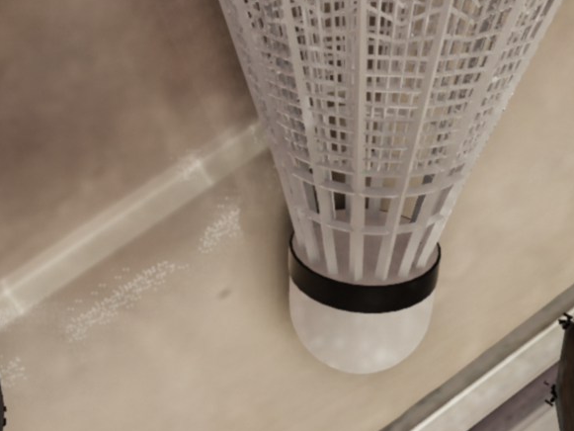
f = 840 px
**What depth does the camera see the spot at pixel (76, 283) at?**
I'd estimate 5.8 in.

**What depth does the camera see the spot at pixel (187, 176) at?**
I'd estimate 5.9 in.

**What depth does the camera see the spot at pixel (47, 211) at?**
I'd estimate 5.6 in.

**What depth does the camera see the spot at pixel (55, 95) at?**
I'd estimate 5.4 in.

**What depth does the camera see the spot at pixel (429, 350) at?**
I'd estimate 7.1 in.

